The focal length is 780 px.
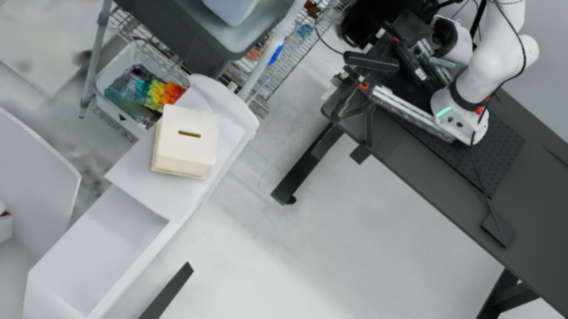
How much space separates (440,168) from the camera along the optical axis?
8.675ft

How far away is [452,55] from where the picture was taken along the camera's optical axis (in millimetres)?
2681

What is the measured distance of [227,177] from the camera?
10.596 ft

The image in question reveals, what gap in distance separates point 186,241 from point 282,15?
1099 millimetres

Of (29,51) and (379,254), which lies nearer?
(29,51)

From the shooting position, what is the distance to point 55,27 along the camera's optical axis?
320.0 cm

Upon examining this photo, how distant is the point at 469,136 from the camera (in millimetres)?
2644

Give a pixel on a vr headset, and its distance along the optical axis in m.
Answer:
(454,55), 2.683 m

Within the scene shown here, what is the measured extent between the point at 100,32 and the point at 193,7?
0.454 m

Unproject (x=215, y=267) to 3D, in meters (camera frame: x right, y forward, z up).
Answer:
(-0.270, 3.057, -0.427)

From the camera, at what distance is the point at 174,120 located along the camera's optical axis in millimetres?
2192

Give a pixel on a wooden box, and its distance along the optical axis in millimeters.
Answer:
(183, 137), 2180 millimeters

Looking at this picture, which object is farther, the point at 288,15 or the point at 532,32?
the point at 532,32

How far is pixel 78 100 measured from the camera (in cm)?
314.8

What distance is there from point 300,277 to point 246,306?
0.868ft

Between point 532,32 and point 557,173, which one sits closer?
point 557,173

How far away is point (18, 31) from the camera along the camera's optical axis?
123.59 inches

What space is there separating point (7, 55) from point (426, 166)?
1703mm

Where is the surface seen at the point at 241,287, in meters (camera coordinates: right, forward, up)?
(-0.168, 3.060, -0.506)
